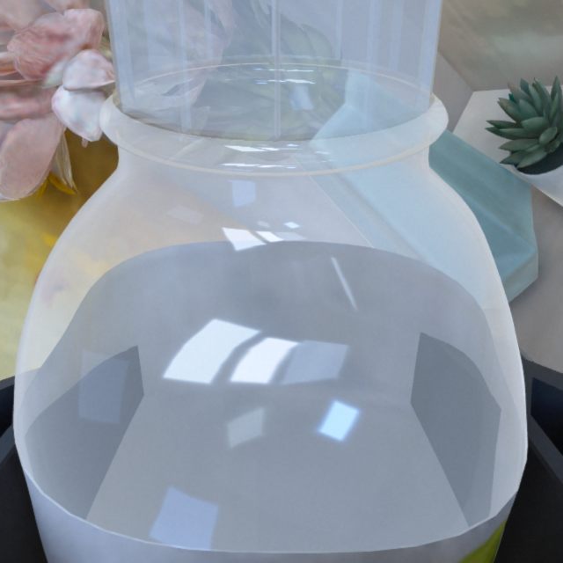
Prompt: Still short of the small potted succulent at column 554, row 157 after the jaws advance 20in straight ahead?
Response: No

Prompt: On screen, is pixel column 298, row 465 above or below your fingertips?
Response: Below

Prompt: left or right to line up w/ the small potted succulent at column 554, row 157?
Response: Right

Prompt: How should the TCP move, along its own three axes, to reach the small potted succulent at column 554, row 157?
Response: Right by 7.3in; down by 0.9in; forward by 12.4in

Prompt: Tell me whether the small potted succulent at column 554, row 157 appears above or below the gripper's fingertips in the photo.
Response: Above

